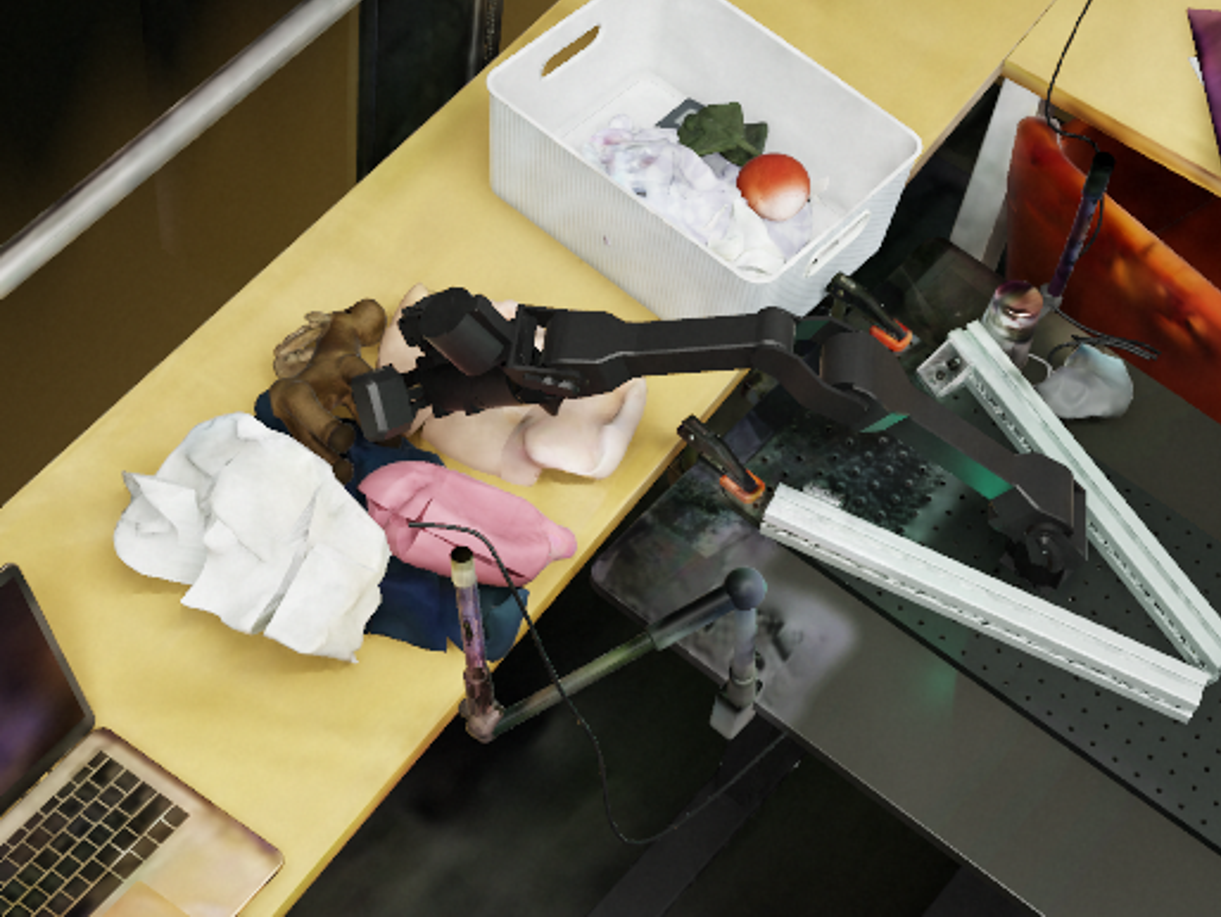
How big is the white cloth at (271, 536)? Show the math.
True span ≈ 23.5 cm
Endpoints: (148, 475), (380, 590)
Span in the image = √((380 - 148)² + (590 - 475)²) = 259 px
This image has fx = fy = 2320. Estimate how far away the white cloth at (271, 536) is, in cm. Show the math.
Depth = focal length × true span / span in the image = 2320 × 23.5 / 259 = 210.5 cm
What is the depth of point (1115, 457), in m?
2.449
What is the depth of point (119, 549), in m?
2.094
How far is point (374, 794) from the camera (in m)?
2.064
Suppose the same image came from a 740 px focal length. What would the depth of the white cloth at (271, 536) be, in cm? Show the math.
Depth = focal length × true span / span in the image = 740 × 23.5 / 259 = 67.1 cm
